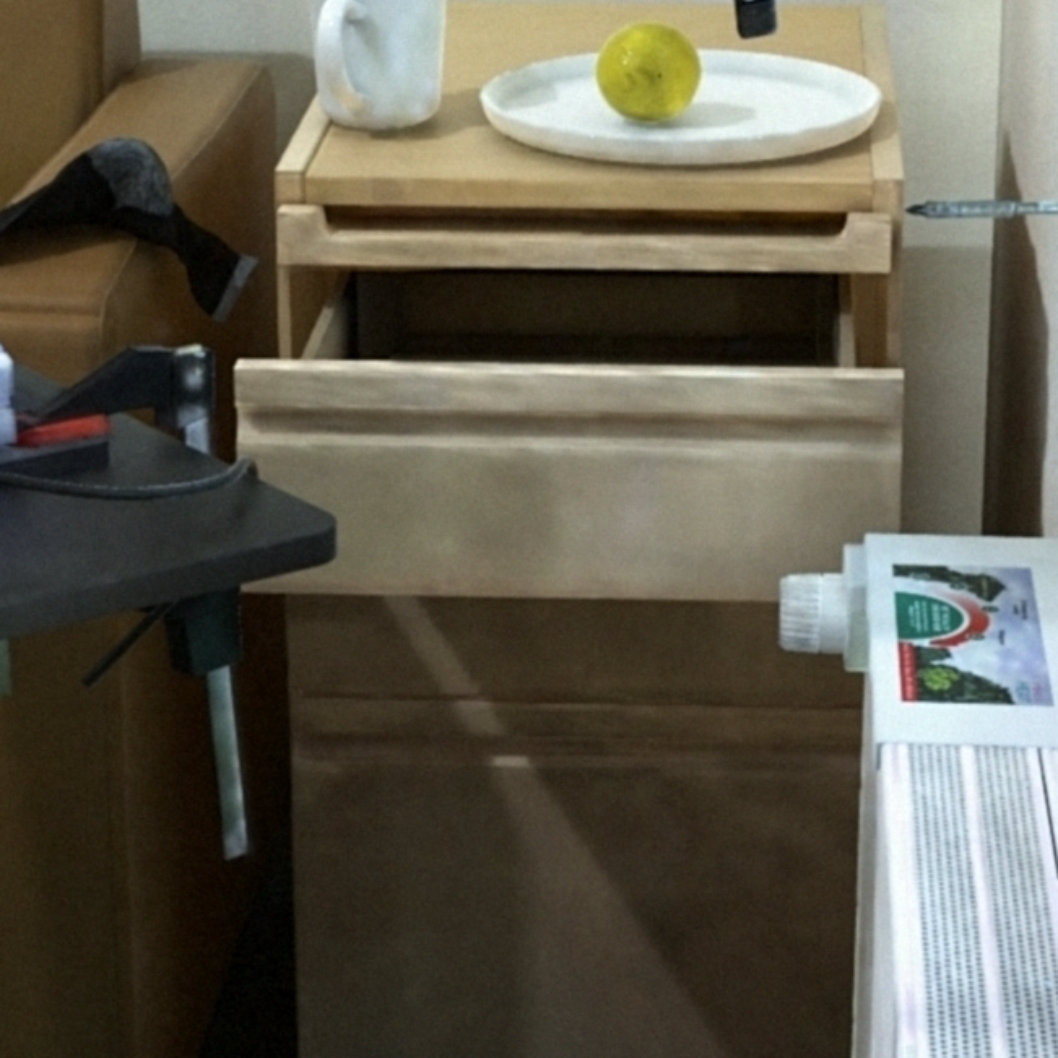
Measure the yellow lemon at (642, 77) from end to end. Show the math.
True span ≈ 6.7 cm
Edge pixels: (612, 108), (684, 35)
Span in pixels = √((684 − 612)² + (108 − 35)²) = 103 px
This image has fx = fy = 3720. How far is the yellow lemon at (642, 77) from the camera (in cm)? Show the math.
Depth = focal length × true span / span in pixels = 3720 × 6.7 / 103 = 242.0 cm
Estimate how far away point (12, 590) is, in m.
1.59
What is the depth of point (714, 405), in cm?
214.3
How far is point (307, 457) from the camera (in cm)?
216.3
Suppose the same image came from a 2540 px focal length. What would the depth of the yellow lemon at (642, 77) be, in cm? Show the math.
Depth = focal length × true span / span in pixels = 2540 × 6.7 / 103 = 165.2 cm
